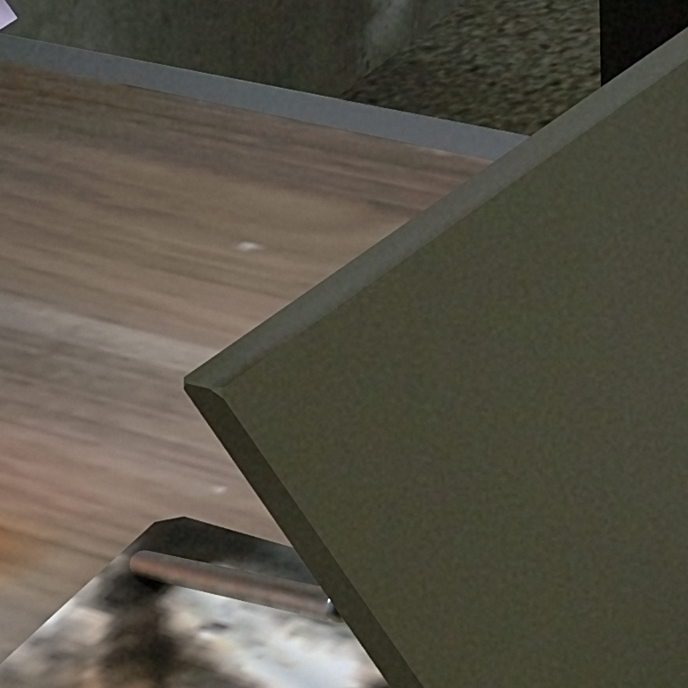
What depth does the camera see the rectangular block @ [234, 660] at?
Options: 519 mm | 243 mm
519 mm
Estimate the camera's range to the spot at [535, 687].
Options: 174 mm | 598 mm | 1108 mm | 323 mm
323 mm
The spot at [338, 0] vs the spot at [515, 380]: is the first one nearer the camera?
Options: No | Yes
No
